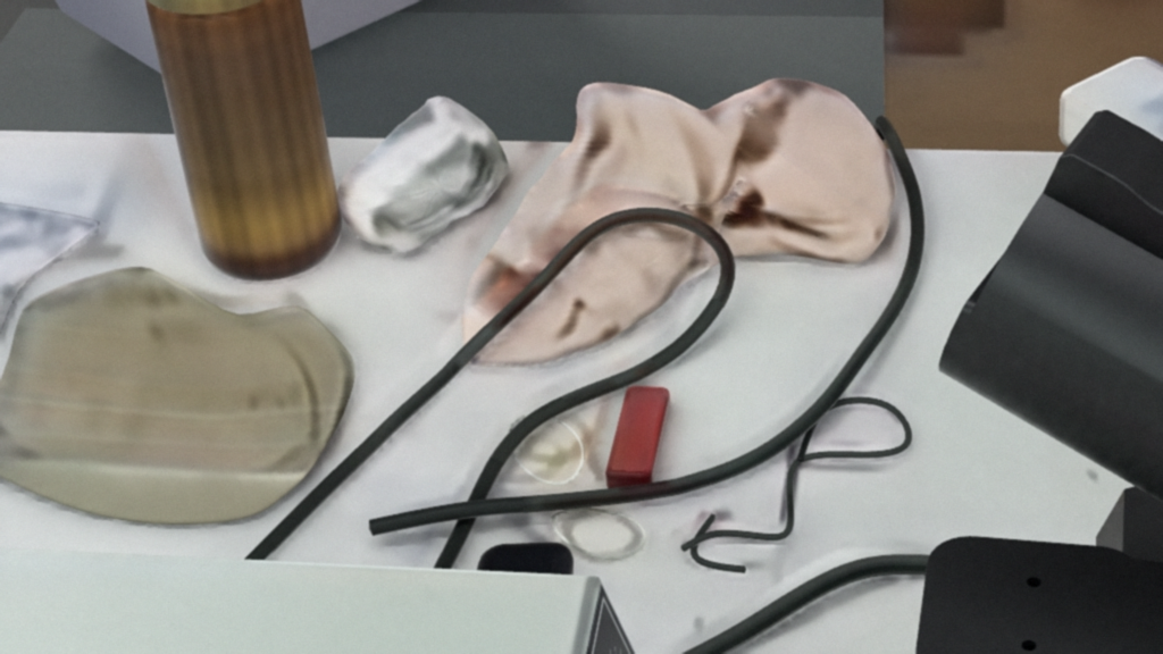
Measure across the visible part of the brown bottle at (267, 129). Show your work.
Real span ≈ 7.2 cm
Edges: (177, 146), (323, 119)
Span in the image = √((323 − 177)² + (146 − 119)²) = 148 px
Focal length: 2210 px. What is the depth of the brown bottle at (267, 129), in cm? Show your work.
Distance = focal length × real span / span in the image = 2210 × 7.2 / 148 = 107.5 cm
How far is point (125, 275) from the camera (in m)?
1.09
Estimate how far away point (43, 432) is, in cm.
100.2
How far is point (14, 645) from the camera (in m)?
0.73
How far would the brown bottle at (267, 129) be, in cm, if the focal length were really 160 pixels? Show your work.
Distance = focal length × real span / span in the image = 160 × 7.2 / 148 = 7.8 cm
